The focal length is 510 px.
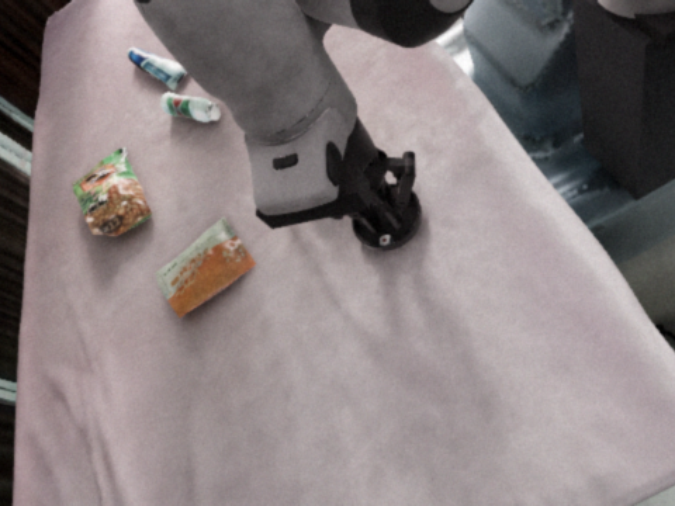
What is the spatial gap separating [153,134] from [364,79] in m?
0.392

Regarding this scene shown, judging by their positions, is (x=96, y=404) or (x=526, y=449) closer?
(x=526, y=449)

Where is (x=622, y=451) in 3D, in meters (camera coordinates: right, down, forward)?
(0.223, 0.156, 0.388)

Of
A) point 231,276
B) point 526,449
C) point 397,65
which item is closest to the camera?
point 526,449

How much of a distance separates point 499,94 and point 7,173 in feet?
3.172

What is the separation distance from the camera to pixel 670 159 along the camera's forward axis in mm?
737

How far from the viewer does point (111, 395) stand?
2.158ft

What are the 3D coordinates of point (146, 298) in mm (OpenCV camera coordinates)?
(-258, 62, 712)

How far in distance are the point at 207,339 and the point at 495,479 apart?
369 millimetres

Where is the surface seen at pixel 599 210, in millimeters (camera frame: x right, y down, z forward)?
(449, -73, 851)

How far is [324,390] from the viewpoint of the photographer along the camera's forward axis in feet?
1.739

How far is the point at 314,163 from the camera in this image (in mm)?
373

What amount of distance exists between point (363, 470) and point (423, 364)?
113 mm

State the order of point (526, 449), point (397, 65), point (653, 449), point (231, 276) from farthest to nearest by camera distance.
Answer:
point (397, 65)
point (231, 276)
point (526, 449)
point (653, 449)

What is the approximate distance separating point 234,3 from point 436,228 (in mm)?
328

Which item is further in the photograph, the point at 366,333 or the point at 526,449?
the point at 366,333

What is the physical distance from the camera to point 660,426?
0.386 meters

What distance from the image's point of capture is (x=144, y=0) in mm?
301

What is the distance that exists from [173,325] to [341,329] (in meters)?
0.243

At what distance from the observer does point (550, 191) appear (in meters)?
0.514

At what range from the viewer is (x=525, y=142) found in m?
0.952

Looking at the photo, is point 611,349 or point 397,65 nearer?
point 611,349

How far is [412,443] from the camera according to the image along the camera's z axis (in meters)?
0.465
